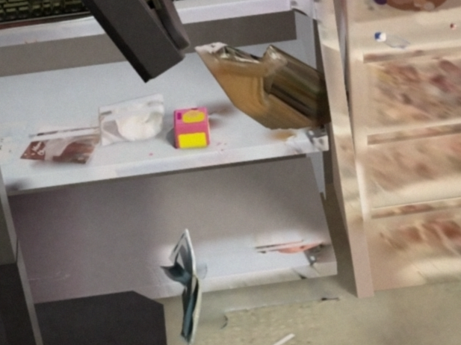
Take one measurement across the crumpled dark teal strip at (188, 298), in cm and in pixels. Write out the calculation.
Actual size: about 24.2 cm
Edges: (180, 236), (194, 341)
Apparent size = sqrt((194 - 180)^2 + (341 - 236)^2) = 106 px
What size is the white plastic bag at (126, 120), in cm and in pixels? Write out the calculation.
Actual size: about 14.3 cm
Edges: (99, 126), (164, 113)
Apparent size = sqrt((164 - 99)^2 + (126 - 113)^2) = 66 px
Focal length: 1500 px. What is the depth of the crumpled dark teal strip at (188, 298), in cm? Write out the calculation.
Depth = focal length * actual size / apparent size = 1500 * 24.2 / 106 = 342.5 cm
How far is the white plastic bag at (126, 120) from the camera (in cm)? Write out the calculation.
Depth = focal length * actual size / apparent size = 1500 * 14.3 / 66 = 325.0 cm
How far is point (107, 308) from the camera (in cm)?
310.8
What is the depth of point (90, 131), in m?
3.292
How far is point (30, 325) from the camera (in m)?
2.745
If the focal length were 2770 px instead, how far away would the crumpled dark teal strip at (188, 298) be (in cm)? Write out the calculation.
Depth = focal length * actual size / apparent size = 2770 * 24.2 / 106 = 632.4 cm
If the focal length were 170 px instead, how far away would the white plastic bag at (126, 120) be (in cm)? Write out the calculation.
Depth = focal length * actual size / apparent size = 170 * 14.3 / 66 = 36.8 cm
